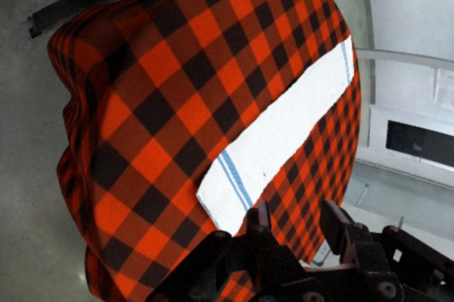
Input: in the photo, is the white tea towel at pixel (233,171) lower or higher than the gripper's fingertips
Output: higher
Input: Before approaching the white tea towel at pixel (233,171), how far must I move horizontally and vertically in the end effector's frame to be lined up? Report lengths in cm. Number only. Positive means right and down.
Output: (-5.4, 3.4)
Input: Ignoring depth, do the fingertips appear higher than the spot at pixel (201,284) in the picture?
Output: yes
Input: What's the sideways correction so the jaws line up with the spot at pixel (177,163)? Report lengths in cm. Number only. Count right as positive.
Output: -12.1
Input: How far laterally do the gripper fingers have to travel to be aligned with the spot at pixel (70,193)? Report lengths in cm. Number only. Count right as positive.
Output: -34.5
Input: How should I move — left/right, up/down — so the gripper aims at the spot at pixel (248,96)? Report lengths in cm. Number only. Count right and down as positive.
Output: (-3.1, -8.2)
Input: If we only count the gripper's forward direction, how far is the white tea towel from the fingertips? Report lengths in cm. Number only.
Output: 21.9
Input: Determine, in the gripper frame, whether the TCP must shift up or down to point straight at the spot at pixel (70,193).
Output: down
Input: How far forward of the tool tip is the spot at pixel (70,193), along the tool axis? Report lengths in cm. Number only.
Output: 18.0
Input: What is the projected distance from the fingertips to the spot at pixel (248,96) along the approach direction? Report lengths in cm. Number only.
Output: 23.5
